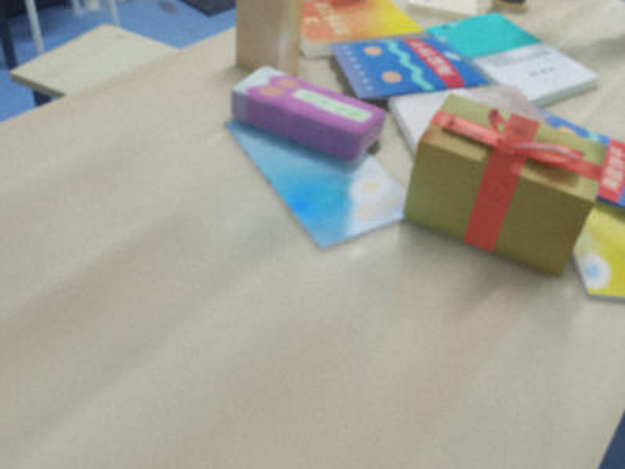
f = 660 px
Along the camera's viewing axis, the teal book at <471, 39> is 45.6 inches out.
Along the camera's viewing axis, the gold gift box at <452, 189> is 29.9 inches out.
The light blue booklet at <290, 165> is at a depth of 34.3 inches.
